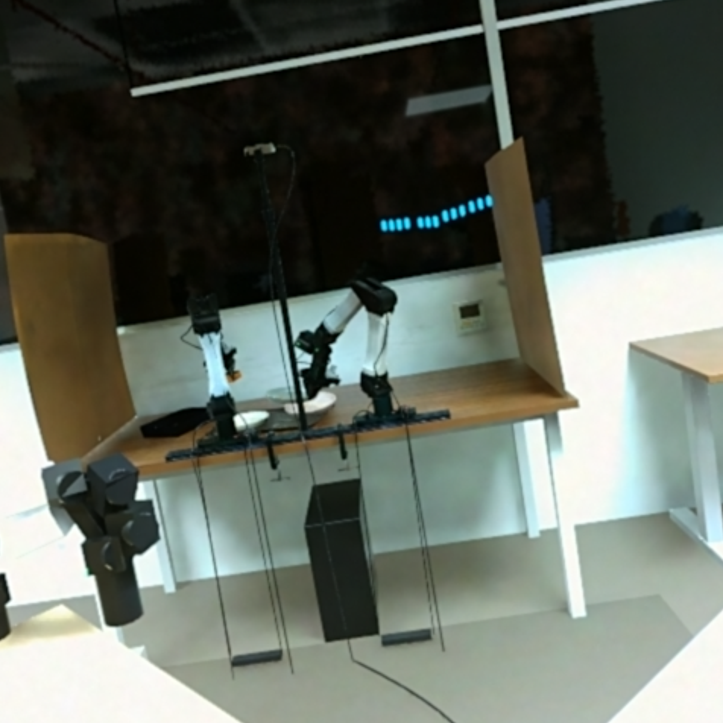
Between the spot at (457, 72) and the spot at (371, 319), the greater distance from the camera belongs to the spot at (457, 72).
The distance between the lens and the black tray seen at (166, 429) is 2.69 m.
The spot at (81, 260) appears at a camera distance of 2.81 m.
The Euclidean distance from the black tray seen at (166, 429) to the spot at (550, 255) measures 1.64 m.
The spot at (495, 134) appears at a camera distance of 3.00 m.
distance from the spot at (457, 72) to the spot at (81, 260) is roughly 1.62 m
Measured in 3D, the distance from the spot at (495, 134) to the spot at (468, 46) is 0.36 m.
